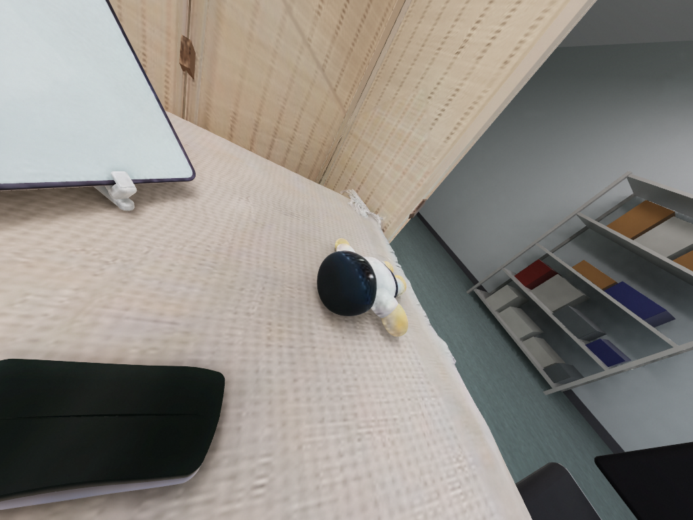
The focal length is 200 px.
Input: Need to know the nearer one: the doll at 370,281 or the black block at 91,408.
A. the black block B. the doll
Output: A. the black block
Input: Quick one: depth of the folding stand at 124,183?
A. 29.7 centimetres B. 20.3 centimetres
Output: B. 20.3 centimetres
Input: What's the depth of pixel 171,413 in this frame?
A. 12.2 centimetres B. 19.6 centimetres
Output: A. 12.2 centimetres
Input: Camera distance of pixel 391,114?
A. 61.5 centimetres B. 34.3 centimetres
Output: A. 61.5 centimetres
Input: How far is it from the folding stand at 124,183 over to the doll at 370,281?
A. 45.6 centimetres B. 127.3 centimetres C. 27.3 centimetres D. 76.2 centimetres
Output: C. 27.3 centimetres
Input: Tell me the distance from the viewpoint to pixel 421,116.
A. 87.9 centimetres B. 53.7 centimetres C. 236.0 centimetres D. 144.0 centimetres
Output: B. 53.7 centimetres
